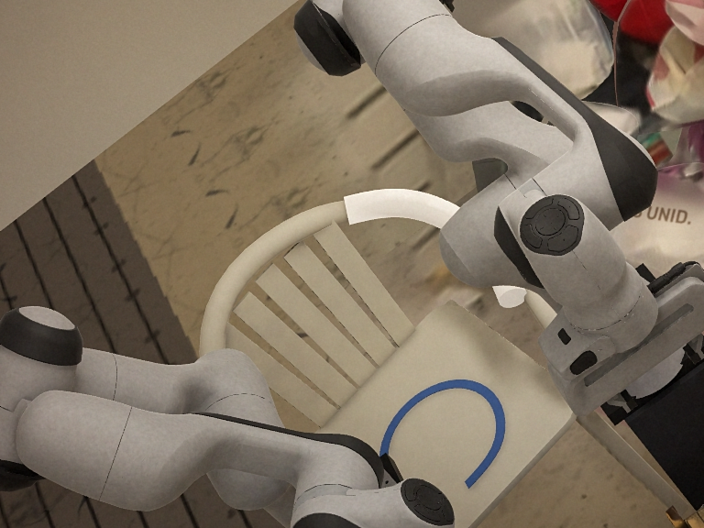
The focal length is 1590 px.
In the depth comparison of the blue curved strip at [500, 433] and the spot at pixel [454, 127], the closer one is the spot at pixel [454, 127].
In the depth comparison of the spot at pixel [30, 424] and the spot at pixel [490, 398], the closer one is the spot at pixel [30, 424].
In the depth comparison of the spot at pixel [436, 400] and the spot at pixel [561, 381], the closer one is the spot at pixel [561, 381].
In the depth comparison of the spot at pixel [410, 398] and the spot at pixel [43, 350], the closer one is the spot at pixel [43, 350].
